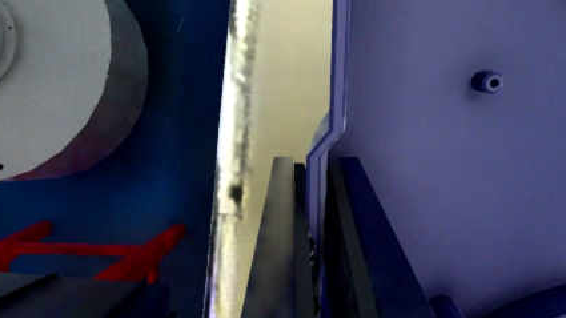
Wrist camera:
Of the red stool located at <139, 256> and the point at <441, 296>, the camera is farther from the red stool located at <139, 256>.
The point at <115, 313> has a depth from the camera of 39 cm.
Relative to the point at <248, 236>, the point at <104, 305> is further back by 24 cm.
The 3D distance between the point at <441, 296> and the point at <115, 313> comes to 38 cm.
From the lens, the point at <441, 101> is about 8 cm away.
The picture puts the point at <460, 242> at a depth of 9 cm.
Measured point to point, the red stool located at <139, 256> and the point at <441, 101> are 76 cm apart.
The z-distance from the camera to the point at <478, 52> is 8 cm.
